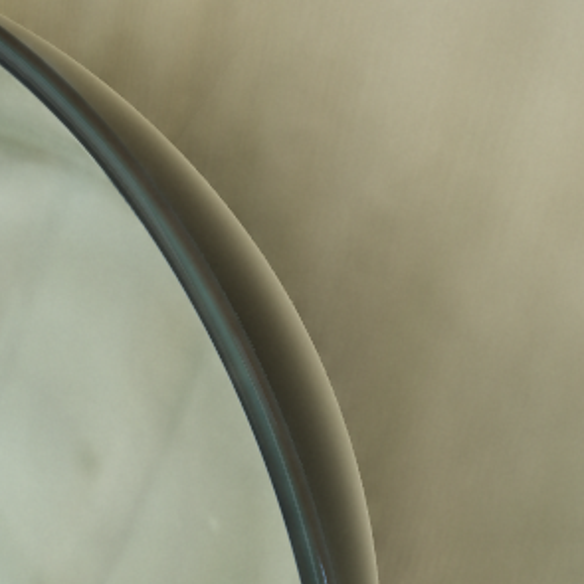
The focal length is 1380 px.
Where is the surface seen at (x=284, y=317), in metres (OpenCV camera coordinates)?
(-0.001, 0.004, 0.189)

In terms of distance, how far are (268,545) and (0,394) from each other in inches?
2.92

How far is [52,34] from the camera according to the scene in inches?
10.63

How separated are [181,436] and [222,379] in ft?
0.06

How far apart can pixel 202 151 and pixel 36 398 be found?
0.214 ft

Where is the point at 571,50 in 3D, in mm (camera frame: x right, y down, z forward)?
(40, -35, 200)

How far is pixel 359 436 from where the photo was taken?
24.3cm

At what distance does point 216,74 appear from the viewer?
0.804 ft

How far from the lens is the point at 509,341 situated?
218mm

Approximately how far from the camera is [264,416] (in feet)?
0.56

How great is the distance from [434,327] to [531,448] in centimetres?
2.5

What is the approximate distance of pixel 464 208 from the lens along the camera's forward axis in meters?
0.22

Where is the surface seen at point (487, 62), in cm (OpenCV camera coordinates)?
(2.9, -3.4, 20.9)

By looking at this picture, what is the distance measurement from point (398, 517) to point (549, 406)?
4.0 centimetres

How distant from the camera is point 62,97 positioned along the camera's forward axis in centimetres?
18.1

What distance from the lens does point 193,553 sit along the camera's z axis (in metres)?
0.26

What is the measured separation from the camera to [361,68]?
225mm
